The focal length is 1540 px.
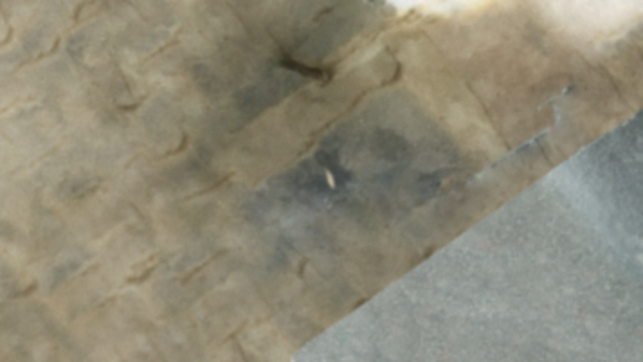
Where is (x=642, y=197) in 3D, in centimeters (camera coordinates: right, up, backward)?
(46.4, -2.4, -222.6)

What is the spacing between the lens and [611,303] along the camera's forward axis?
2166 mm

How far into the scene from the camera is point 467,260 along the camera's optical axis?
220.0cm

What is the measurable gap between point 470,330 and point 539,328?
0.10 m

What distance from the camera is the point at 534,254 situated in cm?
219.9

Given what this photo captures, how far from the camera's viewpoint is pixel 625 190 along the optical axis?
2.23 meters

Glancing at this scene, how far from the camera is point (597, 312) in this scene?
2.16 metres

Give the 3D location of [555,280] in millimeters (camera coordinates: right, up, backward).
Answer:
(331, -140, -2183)

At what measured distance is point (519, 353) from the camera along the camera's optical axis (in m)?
2.14

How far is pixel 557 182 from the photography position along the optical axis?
2.24 metres

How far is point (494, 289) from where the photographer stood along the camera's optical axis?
7.157 ft

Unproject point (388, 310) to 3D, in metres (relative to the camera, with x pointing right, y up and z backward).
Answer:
(0.094, -0.182, -2.175)

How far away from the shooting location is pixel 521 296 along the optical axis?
2.18 metres
